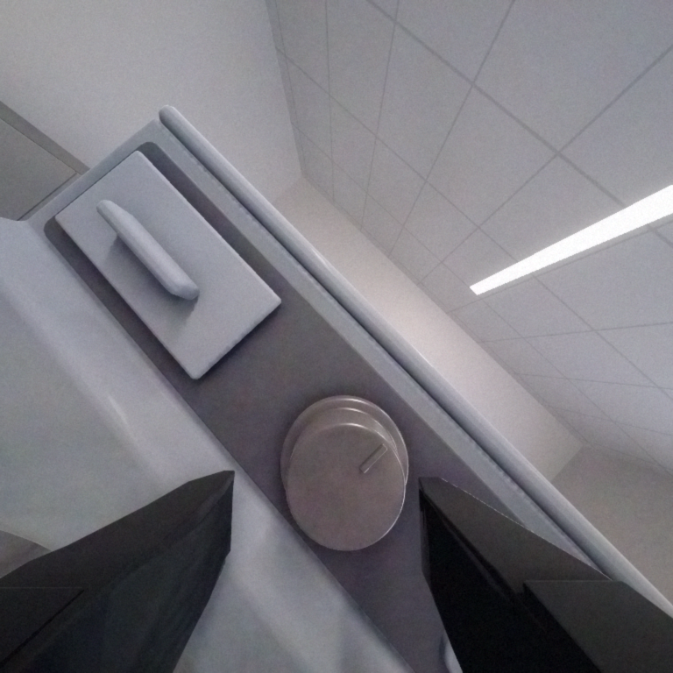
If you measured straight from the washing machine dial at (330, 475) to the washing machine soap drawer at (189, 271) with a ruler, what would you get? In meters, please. 0.098 meters
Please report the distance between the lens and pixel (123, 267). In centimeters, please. 8.6 centimeters
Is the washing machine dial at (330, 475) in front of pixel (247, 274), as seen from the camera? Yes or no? yes
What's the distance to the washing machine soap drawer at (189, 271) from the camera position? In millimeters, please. 85 millimeters
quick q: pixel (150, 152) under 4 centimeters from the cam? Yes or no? no
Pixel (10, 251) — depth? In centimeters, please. 8.3 centimeters
